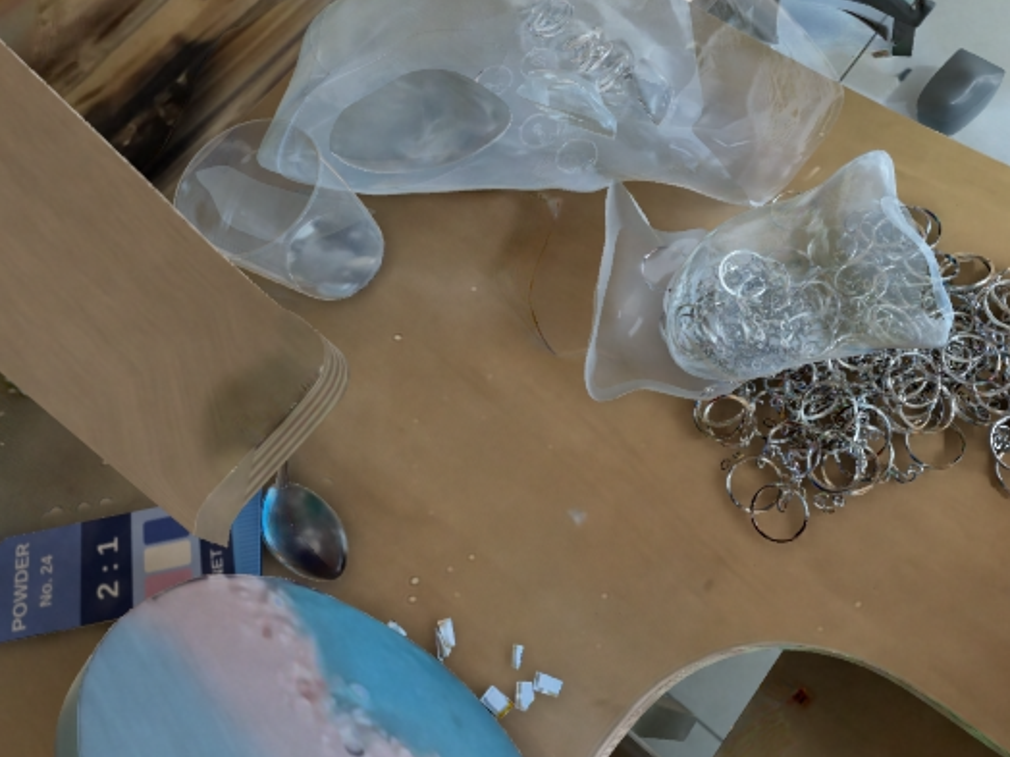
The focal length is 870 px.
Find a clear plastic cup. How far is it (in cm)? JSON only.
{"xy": [295, 243], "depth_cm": 42.1}
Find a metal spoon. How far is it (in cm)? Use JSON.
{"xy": [301, 515], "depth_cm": 41.2}
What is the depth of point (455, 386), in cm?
44.0
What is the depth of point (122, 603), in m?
0.417
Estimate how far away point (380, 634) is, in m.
0.362
